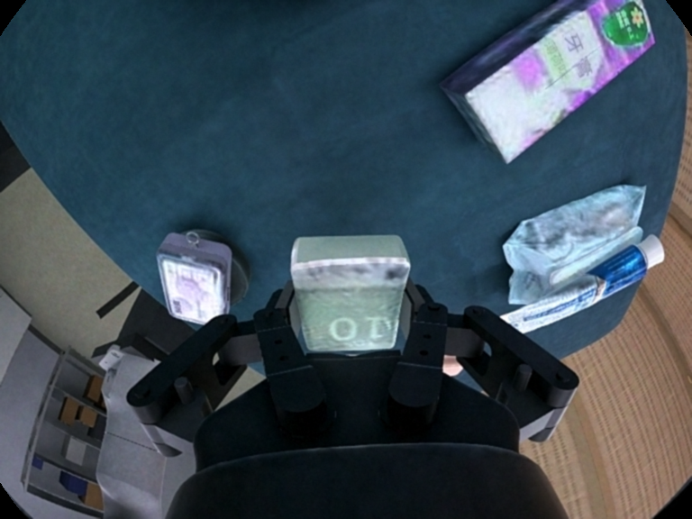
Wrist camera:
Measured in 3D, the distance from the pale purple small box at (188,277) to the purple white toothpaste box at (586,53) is 32.9 cm.
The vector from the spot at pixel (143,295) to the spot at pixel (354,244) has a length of 53.7 cm.
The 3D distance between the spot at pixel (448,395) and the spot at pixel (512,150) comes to 15.1 cm.
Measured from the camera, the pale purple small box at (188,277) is 20.6 cm away.
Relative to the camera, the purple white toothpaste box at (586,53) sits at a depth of 9.5 cm.
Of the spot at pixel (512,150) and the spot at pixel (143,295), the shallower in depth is the spot at pixel (512,150).
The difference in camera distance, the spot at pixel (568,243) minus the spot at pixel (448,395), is 13.1 cm.
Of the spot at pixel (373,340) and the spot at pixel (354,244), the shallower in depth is the spot at pixel (354,244).
